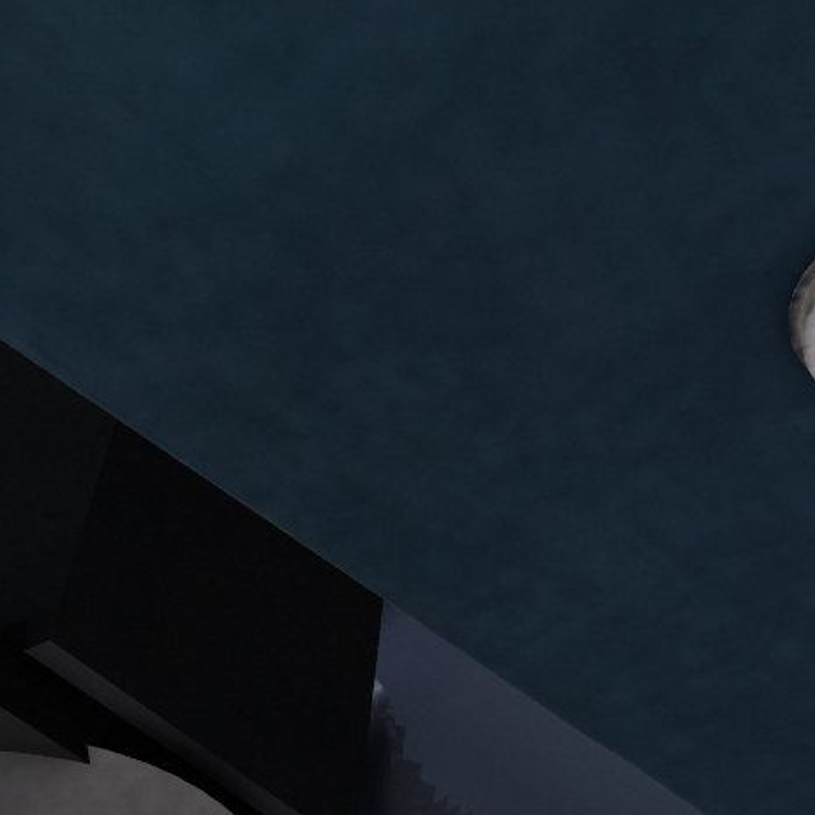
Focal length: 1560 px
Find the left/right offset of pixel column 20, row 327 relative to the tips of the gripper. [millimeters] Number only. Use signs: + is right.
-133

Tell me the along-axis distance from the gripper's tips to pixel column 20, row 327. [millimeters] Number only.
199

